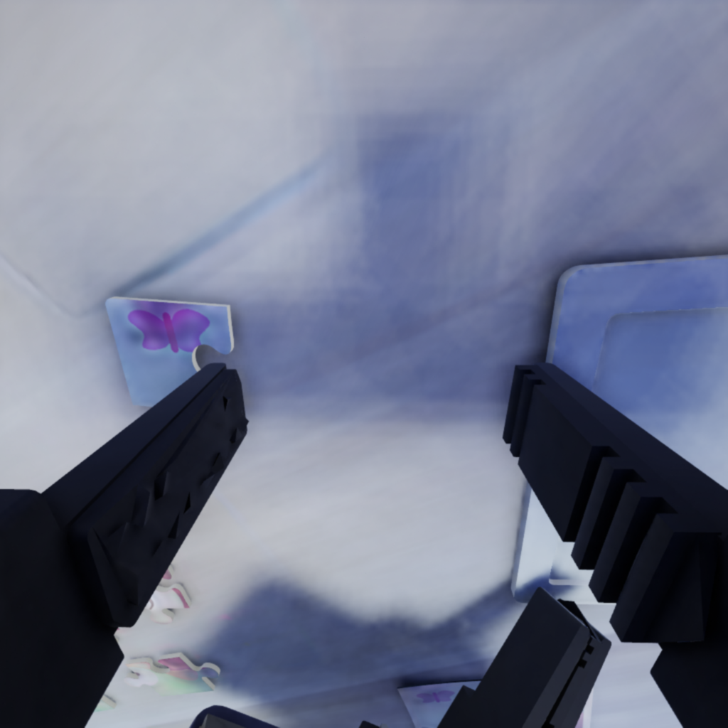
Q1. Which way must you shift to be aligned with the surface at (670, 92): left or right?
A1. right

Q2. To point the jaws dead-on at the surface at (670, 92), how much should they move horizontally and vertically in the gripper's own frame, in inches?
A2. right by 2; up by 2

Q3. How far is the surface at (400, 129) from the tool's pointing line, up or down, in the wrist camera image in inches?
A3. up by 2

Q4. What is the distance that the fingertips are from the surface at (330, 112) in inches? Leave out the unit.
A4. 2

